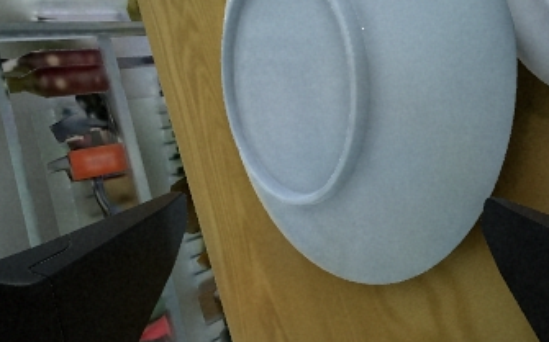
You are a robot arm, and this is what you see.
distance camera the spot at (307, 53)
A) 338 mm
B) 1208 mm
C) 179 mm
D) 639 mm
C)
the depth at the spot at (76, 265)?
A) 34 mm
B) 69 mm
B)
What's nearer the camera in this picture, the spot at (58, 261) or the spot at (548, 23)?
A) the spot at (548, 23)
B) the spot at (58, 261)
B)
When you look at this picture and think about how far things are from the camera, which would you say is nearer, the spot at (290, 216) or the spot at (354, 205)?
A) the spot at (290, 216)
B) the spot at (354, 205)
B)
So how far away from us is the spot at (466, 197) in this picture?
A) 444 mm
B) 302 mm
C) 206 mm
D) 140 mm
D)
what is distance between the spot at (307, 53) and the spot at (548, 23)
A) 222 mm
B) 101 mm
B)
